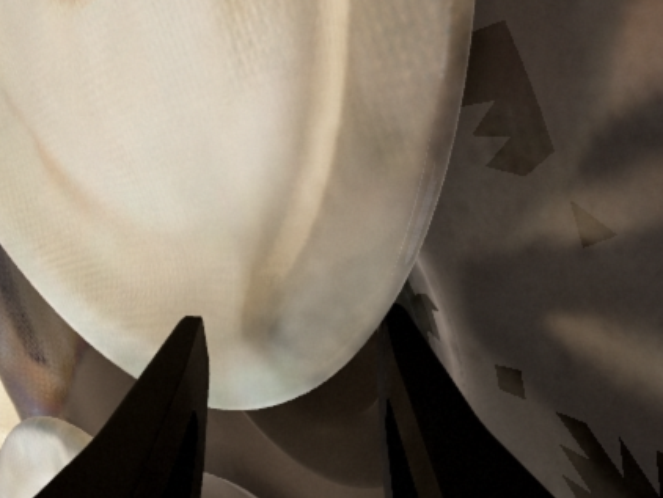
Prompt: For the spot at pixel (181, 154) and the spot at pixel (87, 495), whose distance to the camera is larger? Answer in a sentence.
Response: Of the spot at pixel (181, 154) and the spot at pixel (87, 495), the one with the larger depth is the spot at pixel (181, 154).

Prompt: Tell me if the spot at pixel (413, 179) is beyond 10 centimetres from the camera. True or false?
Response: false

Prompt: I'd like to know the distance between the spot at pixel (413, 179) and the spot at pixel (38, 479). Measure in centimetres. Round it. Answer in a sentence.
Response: Between the spot at pixel (413, 179) and the spot at pixel (38, 479), the distance is 15 centimetres.

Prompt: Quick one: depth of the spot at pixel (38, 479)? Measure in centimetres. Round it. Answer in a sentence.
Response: The spot at pixel (38, 479) has a depth from the camera of 18 centimetres.

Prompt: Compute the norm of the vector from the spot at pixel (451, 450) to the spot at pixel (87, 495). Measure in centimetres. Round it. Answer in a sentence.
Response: The spot at pixel (87, 495) lies at a distance from the spot at pixel (451, 450) of about 4 centimetres.

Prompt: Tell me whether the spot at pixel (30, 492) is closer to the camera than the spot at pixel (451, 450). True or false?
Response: false

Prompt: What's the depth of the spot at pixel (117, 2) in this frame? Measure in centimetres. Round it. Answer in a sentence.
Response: The spot at pixel (117, 2) has a depth from the camera of 13 centimetres.

